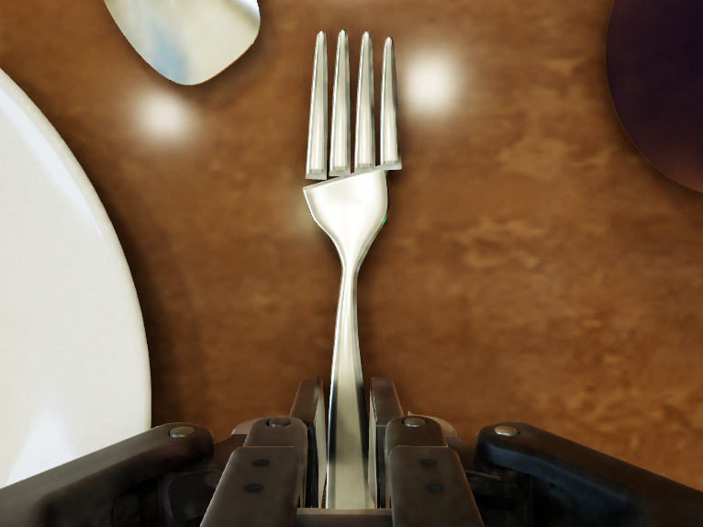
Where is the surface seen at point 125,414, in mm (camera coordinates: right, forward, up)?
(-57, 155, -38)

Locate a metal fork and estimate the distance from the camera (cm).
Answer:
[348,197], 16.7 cm

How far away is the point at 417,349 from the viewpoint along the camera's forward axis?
0.602ft

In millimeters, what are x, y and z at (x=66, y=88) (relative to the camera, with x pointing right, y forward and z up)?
(-80, 174, 49)

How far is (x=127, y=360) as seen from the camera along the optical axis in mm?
153

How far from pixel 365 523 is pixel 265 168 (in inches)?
4.36

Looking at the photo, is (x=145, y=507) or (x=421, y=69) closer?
(x=145, y=507)

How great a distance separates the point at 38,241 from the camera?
6.26 inches

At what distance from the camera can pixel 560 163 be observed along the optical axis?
0.177 m

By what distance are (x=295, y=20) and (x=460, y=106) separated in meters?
0.052

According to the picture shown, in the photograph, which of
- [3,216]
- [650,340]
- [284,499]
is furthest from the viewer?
[650,340]

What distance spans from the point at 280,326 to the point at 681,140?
11.6 centimetres

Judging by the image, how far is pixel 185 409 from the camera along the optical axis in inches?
7.29

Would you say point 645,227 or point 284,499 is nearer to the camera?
point 284,499

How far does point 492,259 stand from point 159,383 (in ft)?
0.346

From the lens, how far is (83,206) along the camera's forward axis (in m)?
0.148

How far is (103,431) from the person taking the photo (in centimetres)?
16.0

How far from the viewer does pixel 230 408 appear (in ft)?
0.608
